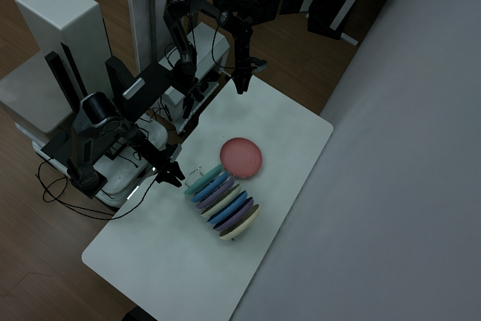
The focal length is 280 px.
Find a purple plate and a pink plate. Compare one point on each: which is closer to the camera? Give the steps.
Purple plate: pixel (223, 188), depth ≈ 104.9 cm
Pink plate: pixel (234, 157), depth ≈ 132.4 cm
Comparison: 104.9 < 132.4
Answer: purple plate
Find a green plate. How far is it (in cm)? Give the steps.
Location: (203, 180)
Opposite edges: (185, 195), (223, 166)
Size in pixels = √((223 − 185)² + (195 − 166)²) = 48 px
Actual size ≈ 18.8 cm
Depth = focal length × actual size / size in pixels = 280 × 18.8 / 48 = 109.7 cm
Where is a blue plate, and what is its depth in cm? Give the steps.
Location: (204, 191)
Opposite edges: (192, 202), (229, 173)
Size in pixels = √((229 − 192)² + (202 − 173)²) = 47 px
Actual size ≈ 18.3 cm
Depth = focal length × actual size / size in pixels = 280 × 18.3 / 47 = 109.0 cm
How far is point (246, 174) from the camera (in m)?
1.298
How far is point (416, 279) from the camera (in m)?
0.389
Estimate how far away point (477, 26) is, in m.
0.694
